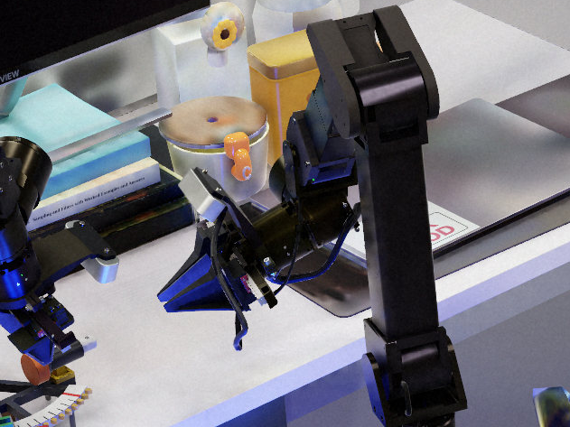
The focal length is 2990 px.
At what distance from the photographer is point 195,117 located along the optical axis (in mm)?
3338

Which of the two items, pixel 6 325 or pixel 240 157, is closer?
pixel 6 325

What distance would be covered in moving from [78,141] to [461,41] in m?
0.61

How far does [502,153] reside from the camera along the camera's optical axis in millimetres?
3339

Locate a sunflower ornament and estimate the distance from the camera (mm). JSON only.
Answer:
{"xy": [219, 29], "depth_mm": 3336}

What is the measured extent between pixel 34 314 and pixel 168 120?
591 mm

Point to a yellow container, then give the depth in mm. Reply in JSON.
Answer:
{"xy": [276, 56], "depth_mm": 3331}

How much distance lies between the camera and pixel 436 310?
2.73 metres

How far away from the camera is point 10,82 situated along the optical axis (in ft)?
10.50

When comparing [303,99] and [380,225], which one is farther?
[303,99]

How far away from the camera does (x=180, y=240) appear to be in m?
3.25

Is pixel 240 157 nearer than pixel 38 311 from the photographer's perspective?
No

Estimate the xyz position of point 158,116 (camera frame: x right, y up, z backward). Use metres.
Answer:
(-0.139, 0.106, -3.284)

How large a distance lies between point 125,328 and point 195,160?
26.9cm

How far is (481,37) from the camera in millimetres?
3650

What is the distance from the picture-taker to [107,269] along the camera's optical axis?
9.251 ft

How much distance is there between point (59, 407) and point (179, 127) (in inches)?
20.76

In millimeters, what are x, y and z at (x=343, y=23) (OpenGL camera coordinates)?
(53, 171, -2692)

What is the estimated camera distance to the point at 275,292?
9.526 feet
